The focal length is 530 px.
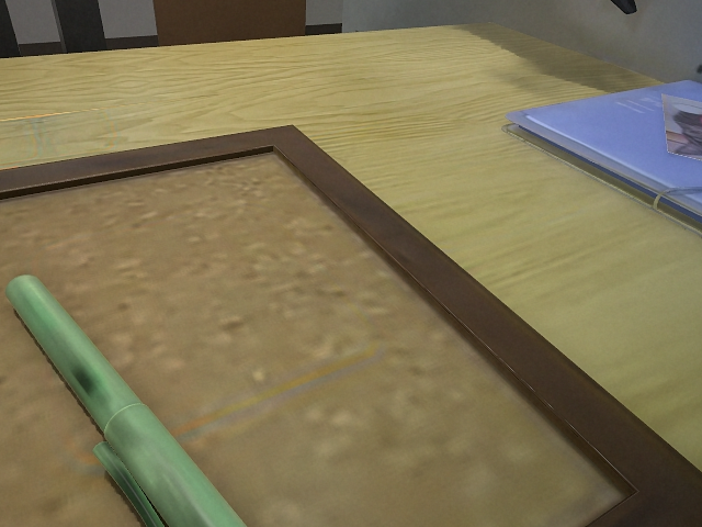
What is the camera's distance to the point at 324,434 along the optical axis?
16.6 centimetres

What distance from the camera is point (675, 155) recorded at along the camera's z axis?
369 millimetres

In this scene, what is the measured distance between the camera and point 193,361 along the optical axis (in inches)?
7.29

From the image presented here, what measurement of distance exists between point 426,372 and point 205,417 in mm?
77

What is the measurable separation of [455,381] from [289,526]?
0.250 feet

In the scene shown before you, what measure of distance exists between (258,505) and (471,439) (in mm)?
69

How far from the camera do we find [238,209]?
26.7 cm

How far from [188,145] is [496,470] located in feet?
0.800

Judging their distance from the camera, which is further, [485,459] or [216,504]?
[485,459]

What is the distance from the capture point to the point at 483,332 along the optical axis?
0.665 feet

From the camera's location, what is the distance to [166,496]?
5.24 inches

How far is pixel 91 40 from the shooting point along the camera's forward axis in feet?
2.062

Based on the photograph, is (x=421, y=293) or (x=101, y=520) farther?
(x=421, y=293)

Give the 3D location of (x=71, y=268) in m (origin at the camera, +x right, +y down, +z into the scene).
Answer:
(-0.117, 0.002, 0.220)

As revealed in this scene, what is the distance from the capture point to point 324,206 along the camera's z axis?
0.276m

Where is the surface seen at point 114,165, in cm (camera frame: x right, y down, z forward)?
(-12.8, -5.3, 28.5)

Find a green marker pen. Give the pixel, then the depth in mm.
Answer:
[93, 370], 162 mm

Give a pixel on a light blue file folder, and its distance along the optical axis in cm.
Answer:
(584, 138), 38.1 cm

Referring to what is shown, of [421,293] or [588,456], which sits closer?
[588,456]
